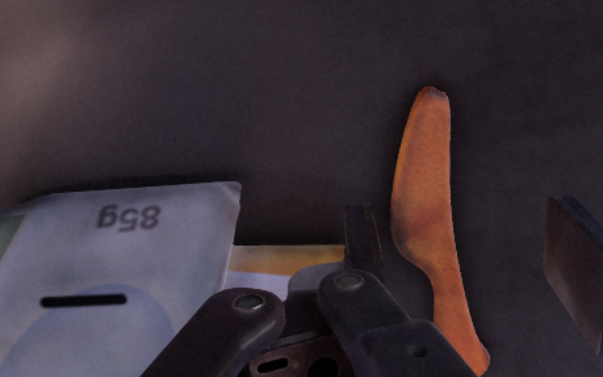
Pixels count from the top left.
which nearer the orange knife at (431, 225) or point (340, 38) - point (340, 38)
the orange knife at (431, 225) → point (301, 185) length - 4.9 centimeters
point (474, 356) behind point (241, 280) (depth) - 7.0 centimeters
